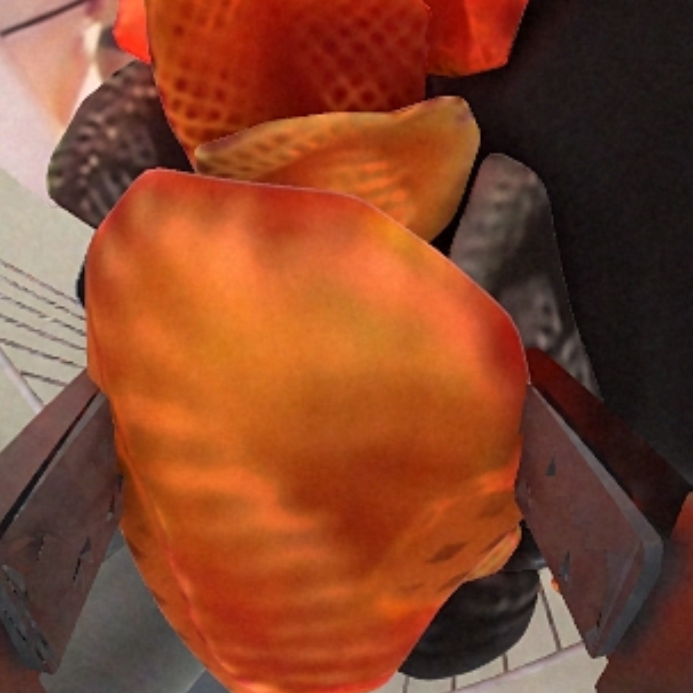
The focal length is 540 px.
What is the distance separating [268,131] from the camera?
170 mm

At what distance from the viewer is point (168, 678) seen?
0.404m

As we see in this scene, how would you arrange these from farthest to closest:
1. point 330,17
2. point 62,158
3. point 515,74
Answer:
point 62,158 → point 515,74 → point 330,17

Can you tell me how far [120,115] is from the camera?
21.4 cm

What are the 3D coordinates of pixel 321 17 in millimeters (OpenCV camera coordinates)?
(-6, -120, 170)

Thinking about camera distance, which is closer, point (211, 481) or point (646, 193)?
point (211, 481)

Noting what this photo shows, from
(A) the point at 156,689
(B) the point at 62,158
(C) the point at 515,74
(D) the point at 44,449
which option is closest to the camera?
(D) the point at 44,449

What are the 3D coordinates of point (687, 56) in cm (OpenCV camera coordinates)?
(12.9, -10.6, 15.1)

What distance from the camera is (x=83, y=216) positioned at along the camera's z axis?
21.2 cm

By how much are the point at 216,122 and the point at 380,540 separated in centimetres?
16.8

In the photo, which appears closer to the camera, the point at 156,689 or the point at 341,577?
the point at 341,577

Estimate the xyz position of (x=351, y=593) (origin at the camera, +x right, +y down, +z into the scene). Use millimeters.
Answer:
(1, 32, 64)

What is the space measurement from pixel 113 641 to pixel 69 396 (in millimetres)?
433

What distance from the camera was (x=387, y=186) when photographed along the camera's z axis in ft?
0.616

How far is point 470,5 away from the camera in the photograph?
171 millimetres

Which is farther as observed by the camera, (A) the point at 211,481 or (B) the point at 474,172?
(B) the point at 474,172

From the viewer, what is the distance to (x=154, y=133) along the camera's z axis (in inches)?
8.15

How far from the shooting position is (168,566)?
0.202 feet

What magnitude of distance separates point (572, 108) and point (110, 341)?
0.195 metres

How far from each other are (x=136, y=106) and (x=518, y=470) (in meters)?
0.228

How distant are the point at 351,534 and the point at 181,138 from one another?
17.0 cm

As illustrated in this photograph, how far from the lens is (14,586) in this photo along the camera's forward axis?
34mm

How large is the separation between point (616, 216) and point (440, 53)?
0.095 meters
